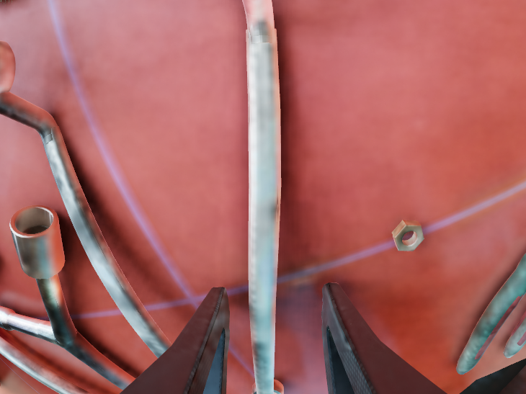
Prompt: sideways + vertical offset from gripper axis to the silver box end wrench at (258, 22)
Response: Left: 0.1in / up: 3.4in

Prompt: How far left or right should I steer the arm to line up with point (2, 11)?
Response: Left: 4.0in

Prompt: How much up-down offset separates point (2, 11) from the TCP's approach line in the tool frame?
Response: Up: 4.4in

